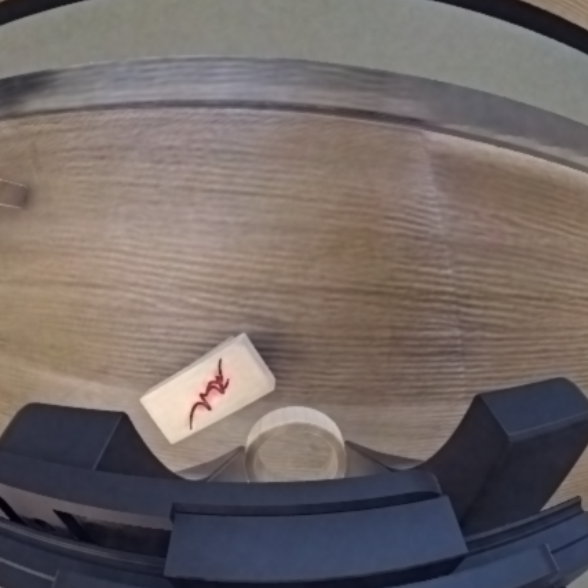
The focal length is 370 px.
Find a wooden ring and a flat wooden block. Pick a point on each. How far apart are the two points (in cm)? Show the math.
Wooden ring: pixel (335, 466), depth ≈ 13.5 cm
Flat wooden block: pixel (205, 378), depth ≈ 16.0 cm
Gap across the image ≈ 6.4 cm
Depth gap = 16.0 - 13.5 = 2.5 cm
Straight-line distance = √(gap across the image² + depth gap²) = √(6.4² + 2.5²) = 6.9 cm
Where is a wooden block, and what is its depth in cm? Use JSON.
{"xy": [15, 194], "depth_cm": 19.3}
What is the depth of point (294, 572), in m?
0.026
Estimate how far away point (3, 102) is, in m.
0.195
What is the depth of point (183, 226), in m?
0.204
